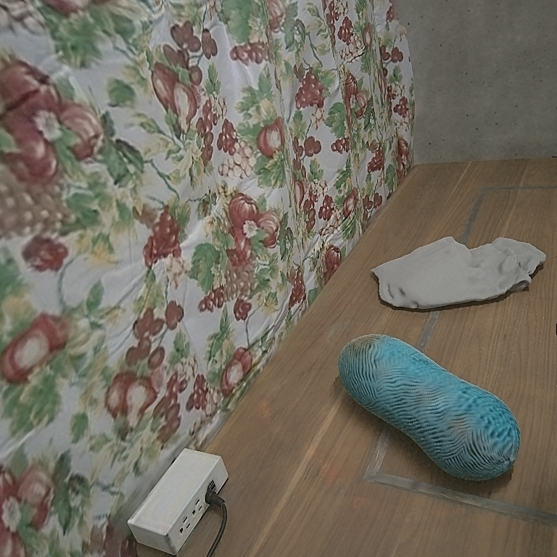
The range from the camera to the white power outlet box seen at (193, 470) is 0.833 m.
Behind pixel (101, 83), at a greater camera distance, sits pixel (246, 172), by 0.302 m.
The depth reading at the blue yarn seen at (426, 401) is 0.783 m.
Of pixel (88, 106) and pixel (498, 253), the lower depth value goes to pixel (88, 106).
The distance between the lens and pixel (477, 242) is 1.334 m.
